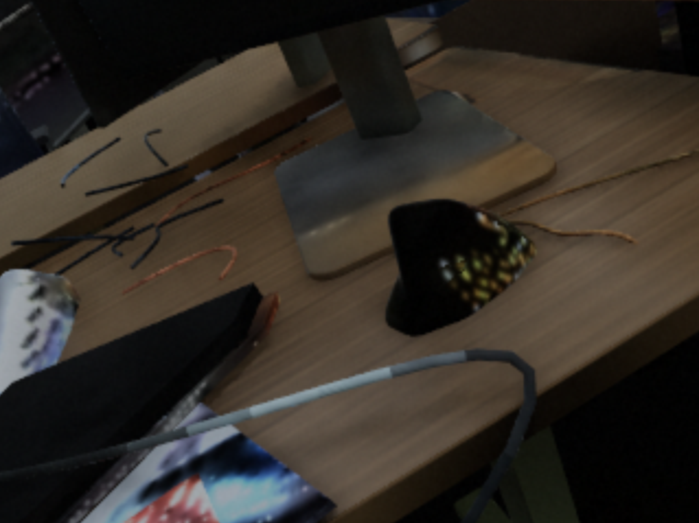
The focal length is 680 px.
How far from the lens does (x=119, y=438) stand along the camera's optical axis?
416mm

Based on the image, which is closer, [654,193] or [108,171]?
[654,193]

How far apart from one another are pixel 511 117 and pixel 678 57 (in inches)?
36.32

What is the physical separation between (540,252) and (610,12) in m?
1.079

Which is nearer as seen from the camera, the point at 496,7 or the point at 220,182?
the point at 220,182

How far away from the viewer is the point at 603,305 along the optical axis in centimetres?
40.4

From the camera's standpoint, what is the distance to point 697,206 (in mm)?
447

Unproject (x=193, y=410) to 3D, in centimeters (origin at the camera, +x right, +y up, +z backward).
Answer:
(-10.2, -9.7, -44.2)

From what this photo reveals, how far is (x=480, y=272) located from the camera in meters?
0.443

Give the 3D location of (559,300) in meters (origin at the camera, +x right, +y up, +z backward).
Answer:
(0.125, -0.023, -0.421)

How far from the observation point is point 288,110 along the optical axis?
0.881 metres

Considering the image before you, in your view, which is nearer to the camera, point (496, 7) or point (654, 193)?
point (654, 193)

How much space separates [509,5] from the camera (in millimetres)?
1268

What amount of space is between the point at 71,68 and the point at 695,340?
1.173 meters

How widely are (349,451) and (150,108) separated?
1.002m

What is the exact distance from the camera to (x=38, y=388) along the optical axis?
0.498 m

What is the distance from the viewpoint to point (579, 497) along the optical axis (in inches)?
45.02
